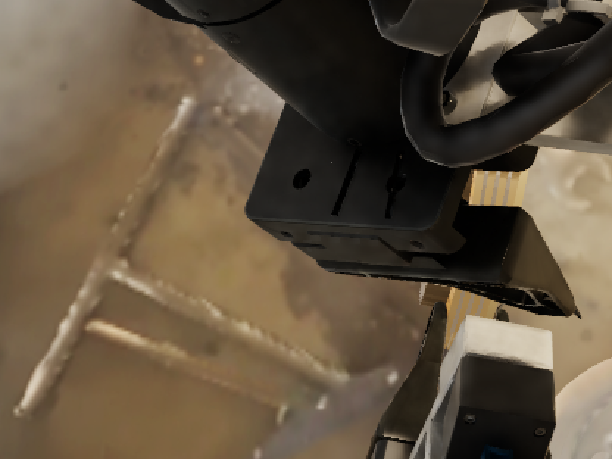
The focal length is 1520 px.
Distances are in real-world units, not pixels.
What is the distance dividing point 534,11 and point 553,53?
0.017 metres

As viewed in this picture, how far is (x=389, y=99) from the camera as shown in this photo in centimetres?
35.8

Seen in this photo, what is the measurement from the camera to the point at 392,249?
1.215ft

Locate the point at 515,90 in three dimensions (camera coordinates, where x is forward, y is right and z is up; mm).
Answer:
(331, 46, 30)

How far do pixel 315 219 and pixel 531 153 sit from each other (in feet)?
0.184

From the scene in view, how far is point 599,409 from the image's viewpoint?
26.07 inches

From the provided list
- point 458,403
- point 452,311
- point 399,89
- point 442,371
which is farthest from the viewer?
point 452,311

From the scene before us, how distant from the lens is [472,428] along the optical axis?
0.452m

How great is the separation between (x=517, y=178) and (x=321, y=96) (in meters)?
0.215

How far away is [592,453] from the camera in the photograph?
0.660 m

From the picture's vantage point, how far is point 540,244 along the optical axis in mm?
393

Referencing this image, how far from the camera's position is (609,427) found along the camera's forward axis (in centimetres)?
66.3

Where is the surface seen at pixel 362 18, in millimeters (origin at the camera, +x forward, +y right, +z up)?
(340, 13, 47)

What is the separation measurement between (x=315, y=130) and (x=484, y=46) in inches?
2.11

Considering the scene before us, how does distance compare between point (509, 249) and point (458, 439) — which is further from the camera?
point (458, 439)

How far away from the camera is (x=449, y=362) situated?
48.4cm

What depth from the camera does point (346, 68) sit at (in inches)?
13.73

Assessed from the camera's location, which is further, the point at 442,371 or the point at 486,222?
the point at 442,371

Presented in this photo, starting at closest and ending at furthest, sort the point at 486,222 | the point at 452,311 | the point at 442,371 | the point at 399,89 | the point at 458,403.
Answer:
the point at 399,89, the point at 486,222, the point at 458,403, the point at 442,371, the point at 452,311

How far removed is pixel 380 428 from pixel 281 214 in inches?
6.66

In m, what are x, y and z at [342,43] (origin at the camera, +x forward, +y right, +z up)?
(0.343, 0.008, 0.042)

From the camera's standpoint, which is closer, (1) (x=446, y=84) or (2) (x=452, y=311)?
(1) (x=446, y=84)
